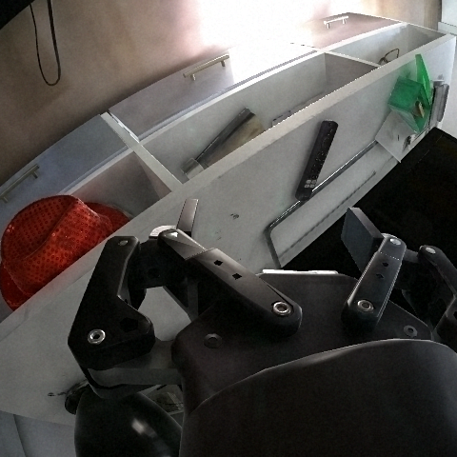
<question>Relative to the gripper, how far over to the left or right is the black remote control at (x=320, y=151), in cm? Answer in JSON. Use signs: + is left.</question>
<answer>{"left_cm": -12.8}</answer>
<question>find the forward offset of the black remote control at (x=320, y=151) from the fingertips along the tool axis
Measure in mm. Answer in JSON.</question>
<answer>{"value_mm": 311}</answer>
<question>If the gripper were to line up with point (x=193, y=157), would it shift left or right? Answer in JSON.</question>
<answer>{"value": "left"}</answer>
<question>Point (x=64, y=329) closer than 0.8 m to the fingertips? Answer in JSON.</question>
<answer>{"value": true}</answer>
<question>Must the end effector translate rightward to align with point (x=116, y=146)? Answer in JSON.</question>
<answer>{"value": false}</answer>
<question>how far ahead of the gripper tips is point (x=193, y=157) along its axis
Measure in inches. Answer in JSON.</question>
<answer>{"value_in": 16.9}</answer>
